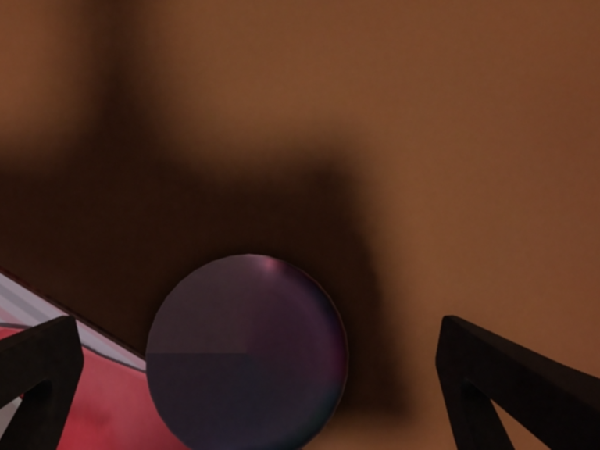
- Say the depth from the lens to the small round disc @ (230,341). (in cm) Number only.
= 12
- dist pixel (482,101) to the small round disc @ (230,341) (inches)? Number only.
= 5
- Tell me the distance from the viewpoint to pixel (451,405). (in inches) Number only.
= 4
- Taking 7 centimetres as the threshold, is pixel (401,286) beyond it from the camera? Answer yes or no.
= Yes
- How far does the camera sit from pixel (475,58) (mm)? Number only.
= 165
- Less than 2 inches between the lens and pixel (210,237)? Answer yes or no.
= No
